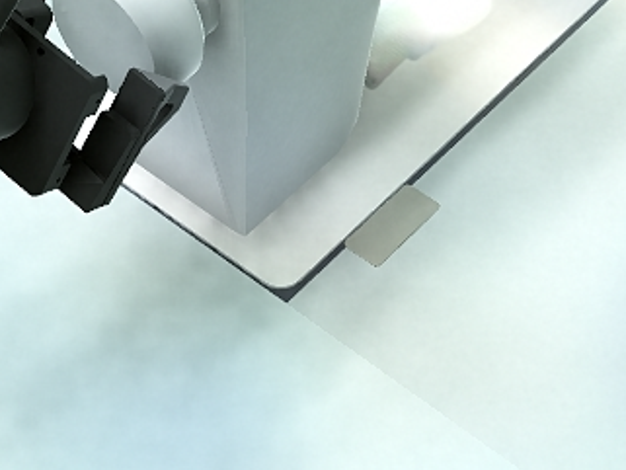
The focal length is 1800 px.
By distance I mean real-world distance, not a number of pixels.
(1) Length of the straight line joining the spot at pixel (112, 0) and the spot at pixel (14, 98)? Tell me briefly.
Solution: Straight line: 9.5 cm.
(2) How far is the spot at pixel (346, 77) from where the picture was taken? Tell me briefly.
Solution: Roughly 101.0 cm from the viewpoint.
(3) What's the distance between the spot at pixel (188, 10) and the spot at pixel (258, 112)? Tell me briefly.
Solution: Just about 10.5 cm.
